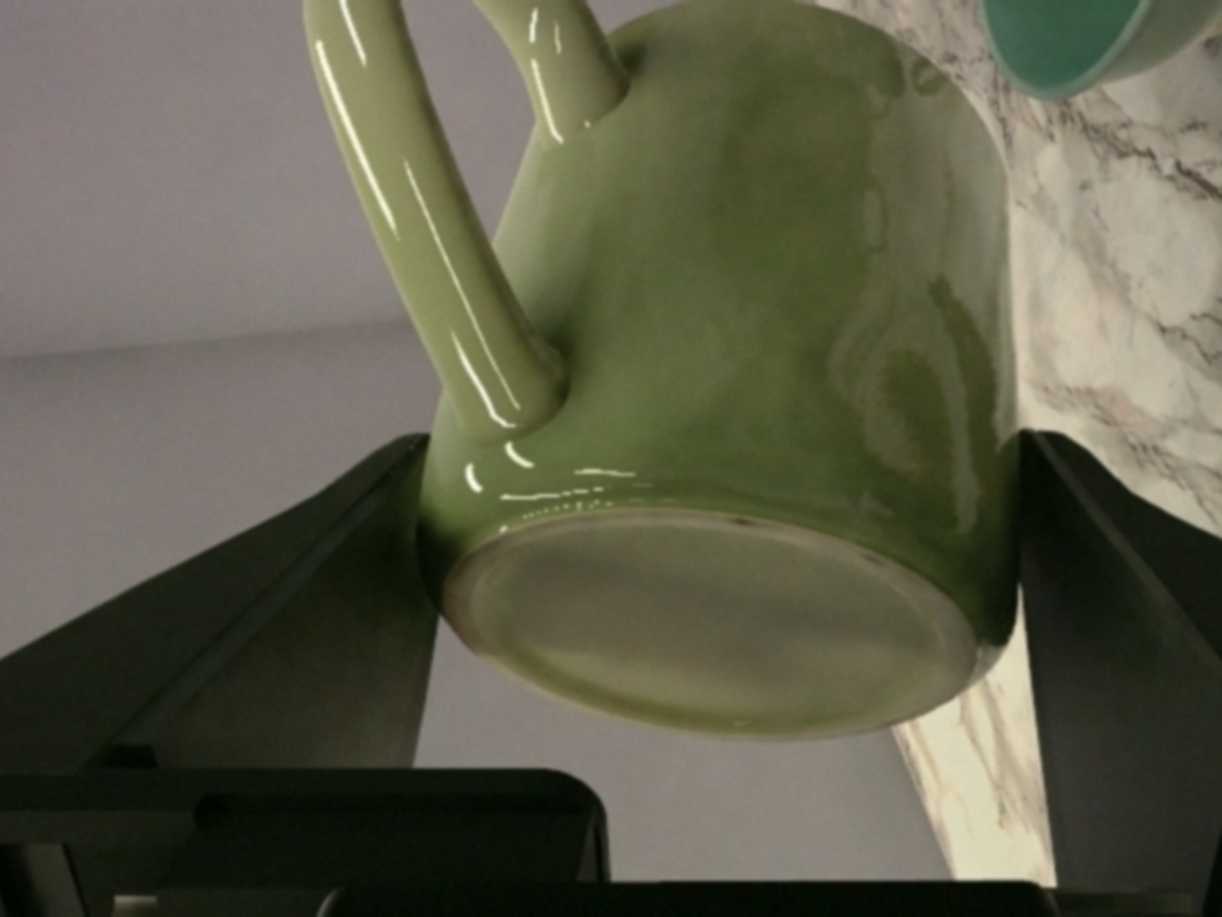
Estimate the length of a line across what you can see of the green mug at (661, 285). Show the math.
Physical span ≈ 11.0 cm
Endpoints: (657, 8), (669, 732)
Span in the image = √((669 - 657)² + (732 - 8)²) = 724 px
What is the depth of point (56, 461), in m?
0.700
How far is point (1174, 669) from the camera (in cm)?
10.3
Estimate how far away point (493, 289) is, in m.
0.120
